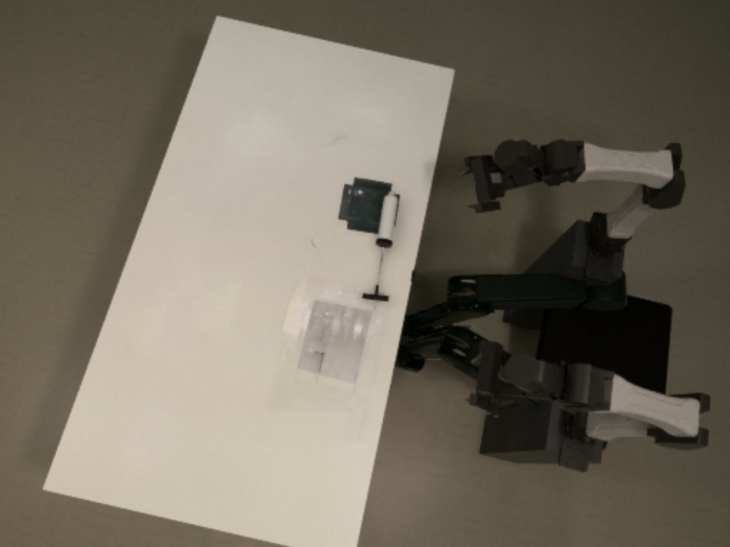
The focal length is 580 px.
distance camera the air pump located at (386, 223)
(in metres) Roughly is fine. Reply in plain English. From the viewpoint of this photo, the air pump located at (386, 223) is 1.5 m away.
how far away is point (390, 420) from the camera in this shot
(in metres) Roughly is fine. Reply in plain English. The camera depth at point (390, 420) is 2.1 m.
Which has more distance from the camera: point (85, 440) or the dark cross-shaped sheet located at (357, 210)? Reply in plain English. Depth comparison of the dark cross-shaped sheet located at (357, 210) and point (85, 440): the farther is the dark cross-shaped sheet located at (357, 210).
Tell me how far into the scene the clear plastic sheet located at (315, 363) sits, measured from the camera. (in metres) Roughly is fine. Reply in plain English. The distance between the camera and the clear plastic sheet located at (315, 363) comes out to 1.4 m.
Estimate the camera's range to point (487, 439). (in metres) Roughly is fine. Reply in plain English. From the viewpoint of this photo, point (487, 439) is 2.0 m away.
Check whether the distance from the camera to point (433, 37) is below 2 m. no
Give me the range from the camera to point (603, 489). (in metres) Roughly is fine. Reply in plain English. From where the picture was taken, point (603, 489) is about 2.1 m away.
